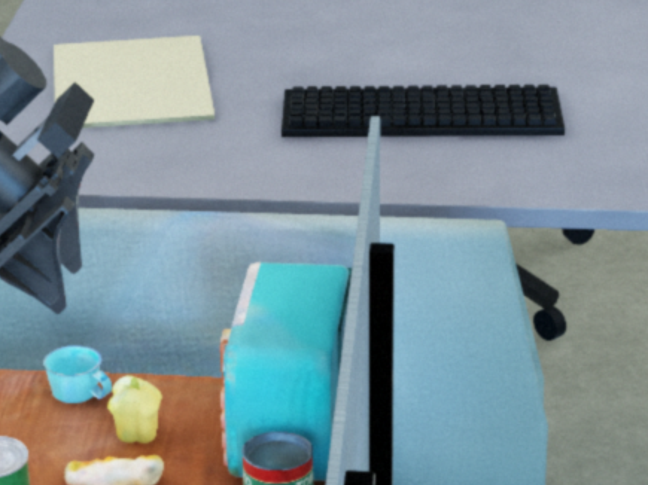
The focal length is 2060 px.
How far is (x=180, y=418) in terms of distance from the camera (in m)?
2.130

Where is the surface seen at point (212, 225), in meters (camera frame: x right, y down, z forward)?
(-0.122, -0.019, 2.254)

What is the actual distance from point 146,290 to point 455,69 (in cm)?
74.7

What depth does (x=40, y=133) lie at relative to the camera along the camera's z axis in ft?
5.973

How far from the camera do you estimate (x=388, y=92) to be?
2.737m

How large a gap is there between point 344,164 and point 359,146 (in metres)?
0.055

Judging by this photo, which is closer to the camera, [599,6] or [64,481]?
[64,481]

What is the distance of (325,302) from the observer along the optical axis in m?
2.032

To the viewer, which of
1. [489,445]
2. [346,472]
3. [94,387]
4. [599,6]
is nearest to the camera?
[346,472]

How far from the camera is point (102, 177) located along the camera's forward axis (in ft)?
8.426

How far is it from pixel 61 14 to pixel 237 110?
455 mm

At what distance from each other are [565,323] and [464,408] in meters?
1.331

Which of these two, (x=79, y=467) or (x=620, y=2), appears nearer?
(x=79, y=467)

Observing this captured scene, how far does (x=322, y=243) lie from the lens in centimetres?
224.6

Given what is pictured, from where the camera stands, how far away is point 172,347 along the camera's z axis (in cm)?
229.9

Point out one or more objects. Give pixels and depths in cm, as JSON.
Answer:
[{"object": "yellow bell pepper", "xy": [131, 415], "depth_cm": 207.0}, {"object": "turquoise cup", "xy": [81, 383], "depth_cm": 213.9}, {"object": "keyboard", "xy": [401, 112], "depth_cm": 268.2}]

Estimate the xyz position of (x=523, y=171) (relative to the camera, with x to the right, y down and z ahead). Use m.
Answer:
(0.245, -0.087, 2.568)

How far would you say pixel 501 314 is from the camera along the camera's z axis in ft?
7.388
